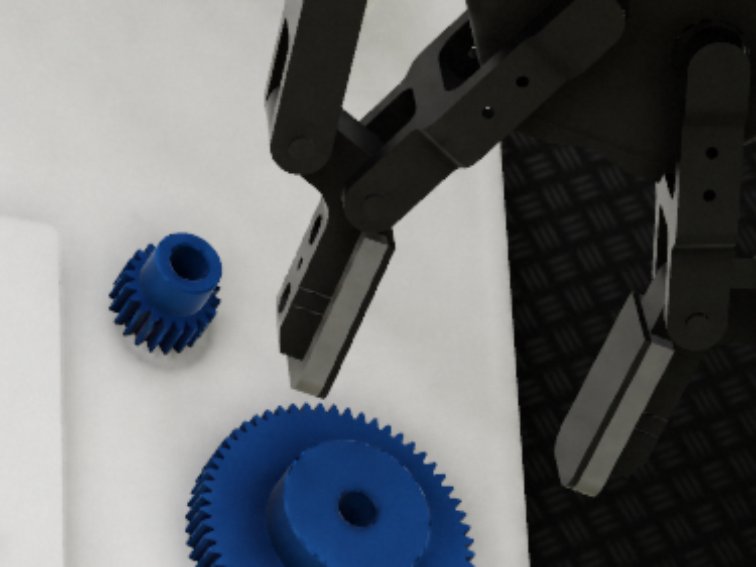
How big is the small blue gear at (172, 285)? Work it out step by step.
True size ≈ 2.7 cm
Edge pixels: (135, 342), (203, 240)
Apparent size = √((203 - 135)² + (342 - 240)²) = 123 px
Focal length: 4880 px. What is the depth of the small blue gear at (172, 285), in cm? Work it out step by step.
Distance = focal length × true size / apparent size = 4880 × 2.7 / 123 = 107.1 cm
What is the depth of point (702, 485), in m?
1.096
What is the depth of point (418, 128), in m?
0.938
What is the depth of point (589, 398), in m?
0.985
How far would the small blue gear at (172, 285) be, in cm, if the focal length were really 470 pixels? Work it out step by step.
Distance = focal length × true size / apparent size = 470 × 2.7 / 123 = 10.3 cm
